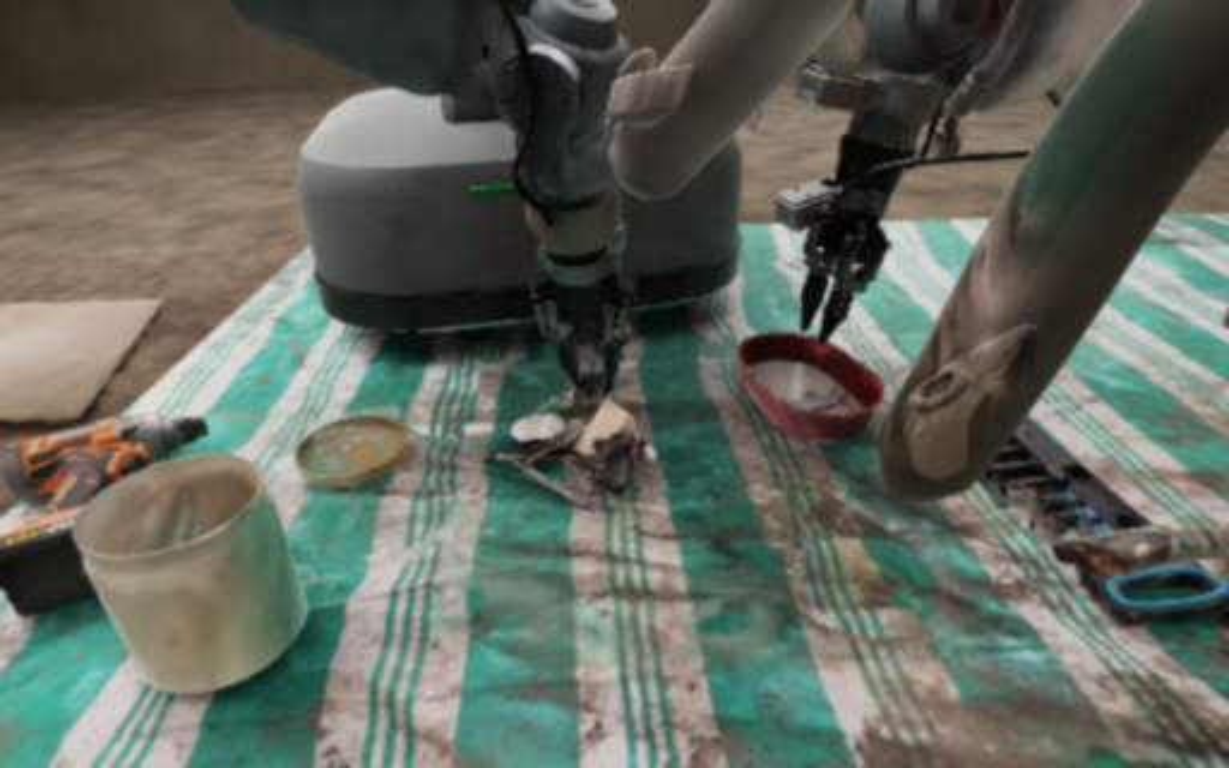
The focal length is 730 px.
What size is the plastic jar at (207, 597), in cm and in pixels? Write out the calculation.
Actual size ≈ 16.5 cm
Edges: (148, 468), (245, 678)
Apparent size = √((245 − 148)² + (678 − 468)²) = 231 px
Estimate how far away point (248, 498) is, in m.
0.55
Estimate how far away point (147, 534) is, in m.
0.54
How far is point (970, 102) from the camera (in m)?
0.39
